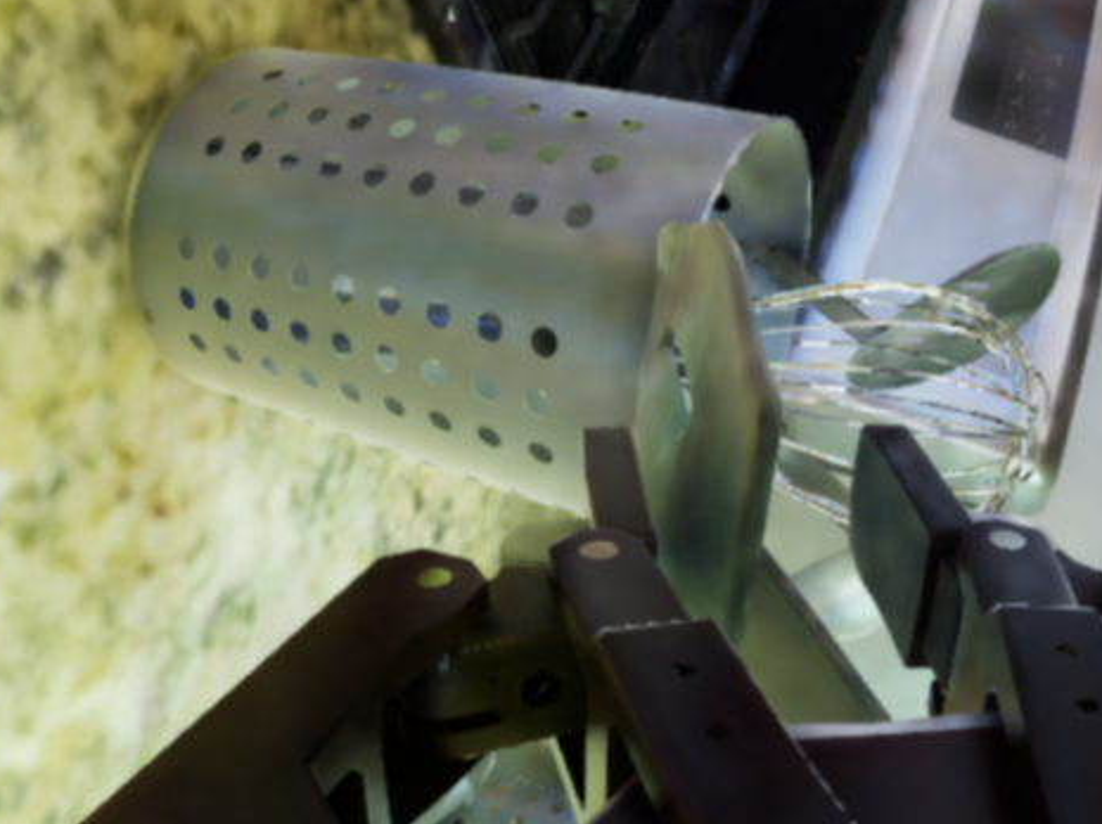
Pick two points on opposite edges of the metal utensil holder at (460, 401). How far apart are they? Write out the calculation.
Real span ≈ 11.0 cm
Opposite edges: (430, 466), (489, 73)
Span in the image = √((489 - 430)² + (466 - 73)²) = 397 px
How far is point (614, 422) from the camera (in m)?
0.252
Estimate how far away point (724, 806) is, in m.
0.075
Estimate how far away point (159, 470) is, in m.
0.358
